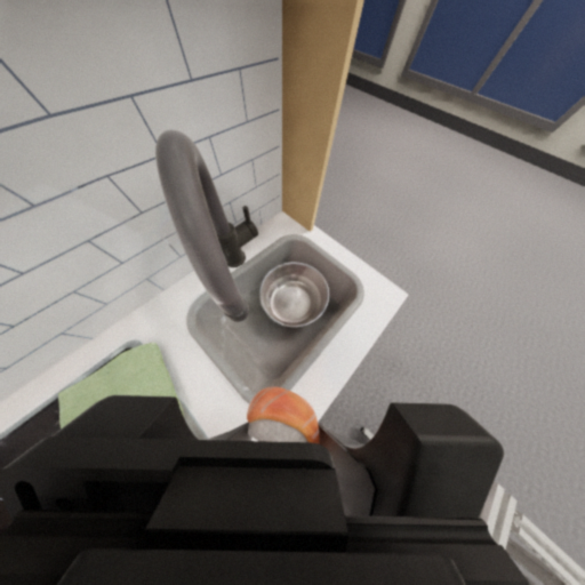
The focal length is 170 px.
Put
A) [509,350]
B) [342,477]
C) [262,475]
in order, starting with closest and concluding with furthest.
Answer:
1. [262,475]
2. [342,477]
3. [509,350]

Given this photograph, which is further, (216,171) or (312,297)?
(312,297)

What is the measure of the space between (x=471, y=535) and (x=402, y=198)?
1.79 metres

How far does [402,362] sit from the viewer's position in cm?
85.2

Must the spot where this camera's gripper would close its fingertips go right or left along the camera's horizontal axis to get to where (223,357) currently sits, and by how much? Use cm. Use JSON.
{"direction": "left", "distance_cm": 8.5}

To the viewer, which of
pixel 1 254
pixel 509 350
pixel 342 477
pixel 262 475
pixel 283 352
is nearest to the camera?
pixel 262 475

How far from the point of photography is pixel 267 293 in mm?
324

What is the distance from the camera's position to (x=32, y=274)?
14.8cm

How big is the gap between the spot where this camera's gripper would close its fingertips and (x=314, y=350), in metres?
0.11

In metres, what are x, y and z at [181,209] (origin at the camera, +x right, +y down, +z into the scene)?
(-0.060, -0.044, 0.091)

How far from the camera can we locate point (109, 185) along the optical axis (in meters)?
0.15

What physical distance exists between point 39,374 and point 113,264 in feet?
0.56

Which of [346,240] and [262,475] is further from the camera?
[346,240]

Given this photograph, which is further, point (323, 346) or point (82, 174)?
point (323, 346)

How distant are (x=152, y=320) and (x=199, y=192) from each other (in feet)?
0.75

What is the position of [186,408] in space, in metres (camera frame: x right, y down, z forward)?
(-0.125, 0.137, 0.201)

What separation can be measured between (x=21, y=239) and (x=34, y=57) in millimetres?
117

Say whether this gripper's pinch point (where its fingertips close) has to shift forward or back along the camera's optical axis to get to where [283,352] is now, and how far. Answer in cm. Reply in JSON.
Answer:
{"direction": "forward", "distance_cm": 16.3}

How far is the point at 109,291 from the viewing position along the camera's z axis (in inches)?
8.02

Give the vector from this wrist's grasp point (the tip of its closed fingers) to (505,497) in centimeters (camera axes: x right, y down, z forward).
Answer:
(23.8, 11.7, 5.2)

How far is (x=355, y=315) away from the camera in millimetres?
263

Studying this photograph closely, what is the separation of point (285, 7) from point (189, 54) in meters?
0.10

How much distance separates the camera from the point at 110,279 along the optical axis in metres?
0.20

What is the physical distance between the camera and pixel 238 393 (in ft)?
0.69

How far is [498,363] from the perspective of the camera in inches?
34.52

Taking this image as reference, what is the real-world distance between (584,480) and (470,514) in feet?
4.97

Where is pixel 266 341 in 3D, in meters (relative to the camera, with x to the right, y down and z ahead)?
(-0.046, 0.086, 0.302)
